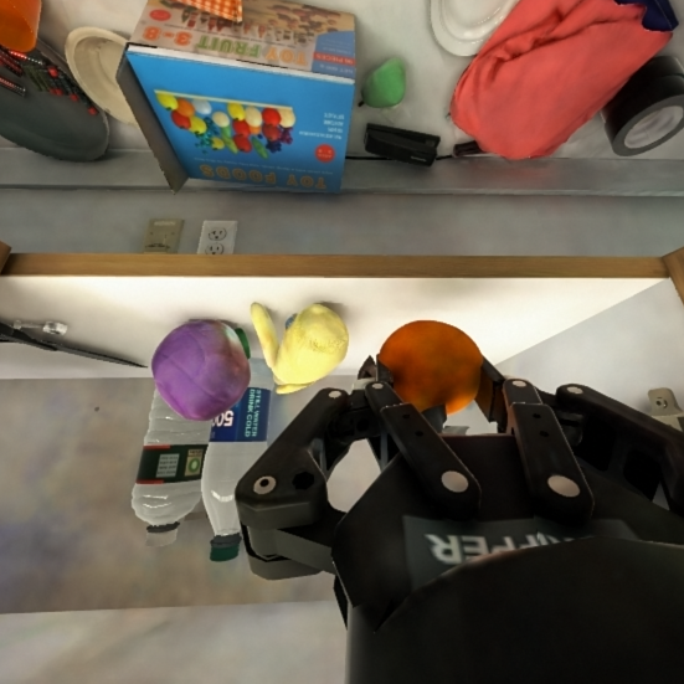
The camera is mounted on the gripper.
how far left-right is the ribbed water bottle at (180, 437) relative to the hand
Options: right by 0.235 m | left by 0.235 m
left by 0.235 m
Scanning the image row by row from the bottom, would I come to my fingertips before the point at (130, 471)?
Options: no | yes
no
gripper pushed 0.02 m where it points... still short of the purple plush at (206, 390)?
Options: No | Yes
Yes
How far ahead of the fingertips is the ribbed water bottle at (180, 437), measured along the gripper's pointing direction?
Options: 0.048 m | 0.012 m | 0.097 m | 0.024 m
0.097 m
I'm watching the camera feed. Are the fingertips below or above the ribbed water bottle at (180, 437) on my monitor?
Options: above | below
above
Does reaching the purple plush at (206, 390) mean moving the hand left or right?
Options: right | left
left
